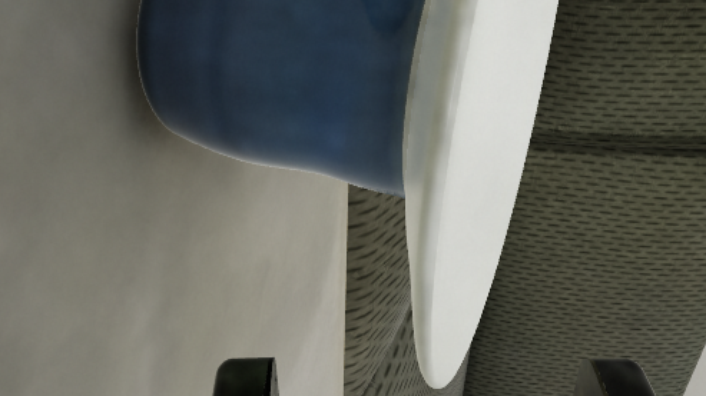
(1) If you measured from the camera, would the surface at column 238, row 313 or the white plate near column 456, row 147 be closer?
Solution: the white plate near column 456, row 147
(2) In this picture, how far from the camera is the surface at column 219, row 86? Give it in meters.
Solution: roughly 0.163m
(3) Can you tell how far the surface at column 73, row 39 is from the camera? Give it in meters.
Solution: roughly 0.154m
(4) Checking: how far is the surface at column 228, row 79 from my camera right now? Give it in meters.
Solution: roughly 0.161m
